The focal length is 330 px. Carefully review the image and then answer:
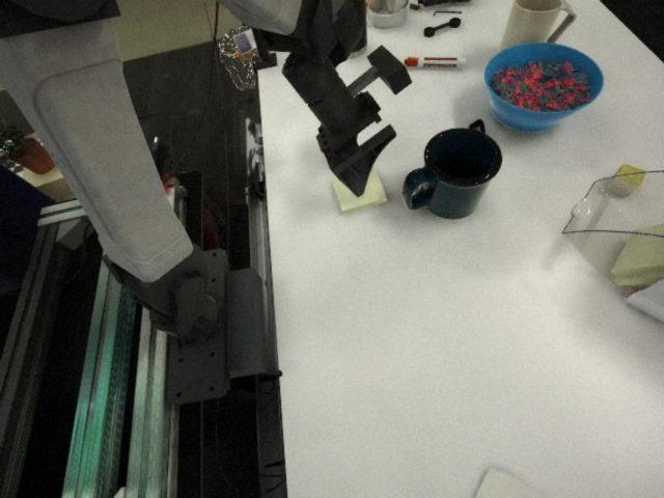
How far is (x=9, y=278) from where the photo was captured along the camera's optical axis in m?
0.500

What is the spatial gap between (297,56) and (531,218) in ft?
1.325

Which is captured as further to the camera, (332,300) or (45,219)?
(45,219)

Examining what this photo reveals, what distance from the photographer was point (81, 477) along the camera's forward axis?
1.245 ft

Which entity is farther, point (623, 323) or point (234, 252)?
point (234, 252)

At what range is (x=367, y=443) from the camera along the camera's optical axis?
39.6 centimetres

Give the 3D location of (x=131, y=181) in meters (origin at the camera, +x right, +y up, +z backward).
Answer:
(-0.152, 0.051, -0.252)

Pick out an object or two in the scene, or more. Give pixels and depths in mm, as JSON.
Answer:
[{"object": "dark teal mug", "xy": [443, 194], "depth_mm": 471}, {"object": "potted plant", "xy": [21, 148], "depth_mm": 614}]

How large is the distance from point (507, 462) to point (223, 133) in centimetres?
186.2

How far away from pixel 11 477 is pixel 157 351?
0.218 meters

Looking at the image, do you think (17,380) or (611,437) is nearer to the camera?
(611,437)

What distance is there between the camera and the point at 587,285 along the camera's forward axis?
1.466ft

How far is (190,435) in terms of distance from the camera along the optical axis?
16.27 inches

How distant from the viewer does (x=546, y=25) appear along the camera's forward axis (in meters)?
0.582

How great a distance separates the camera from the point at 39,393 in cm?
46.0

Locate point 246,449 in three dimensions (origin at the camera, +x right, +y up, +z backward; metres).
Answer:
(-0.283, -0.663, -1.098)

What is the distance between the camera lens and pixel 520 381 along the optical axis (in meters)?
0.405

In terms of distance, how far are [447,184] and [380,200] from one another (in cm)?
12.2
